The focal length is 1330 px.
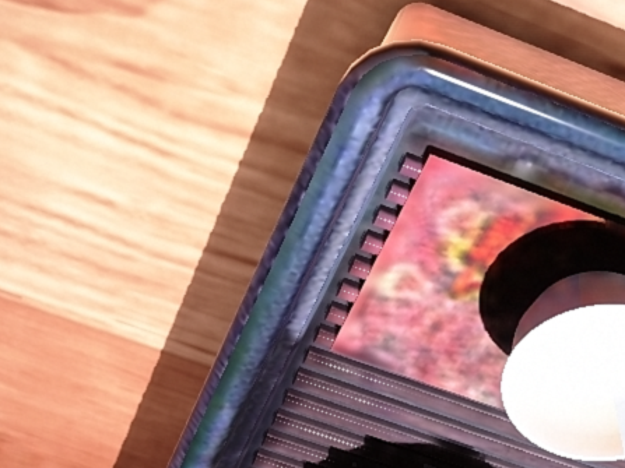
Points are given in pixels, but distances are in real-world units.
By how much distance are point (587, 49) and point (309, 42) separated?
0.083 meters

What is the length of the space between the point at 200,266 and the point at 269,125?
61mm

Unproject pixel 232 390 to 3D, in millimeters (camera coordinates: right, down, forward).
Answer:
(-24, 48, 407)

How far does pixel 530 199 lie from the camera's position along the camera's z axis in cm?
37.1

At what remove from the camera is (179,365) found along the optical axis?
0.478 m

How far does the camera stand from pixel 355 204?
14.72 inches

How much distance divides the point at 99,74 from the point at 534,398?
165mm

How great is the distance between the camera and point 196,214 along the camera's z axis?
17.34 inches

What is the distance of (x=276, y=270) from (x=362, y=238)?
2.8 centimetres

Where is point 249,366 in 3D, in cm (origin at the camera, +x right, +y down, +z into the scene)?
(-1.9, 4.0, 40.1)

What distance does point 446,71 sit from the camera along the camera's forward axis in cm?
34.1

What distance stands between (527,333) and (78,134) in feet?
0.527

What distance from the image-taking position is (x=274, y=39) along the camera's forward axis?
403mm

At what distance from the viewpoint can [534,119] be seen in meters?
0.346

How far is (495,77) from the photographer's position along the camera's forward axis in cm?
34.3

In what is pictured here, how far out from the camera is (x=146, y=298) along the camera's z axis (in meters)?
0.462

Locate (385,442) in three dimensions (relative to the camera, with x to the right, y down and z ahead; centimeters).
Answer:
(2.4, 6.8, 43.3)
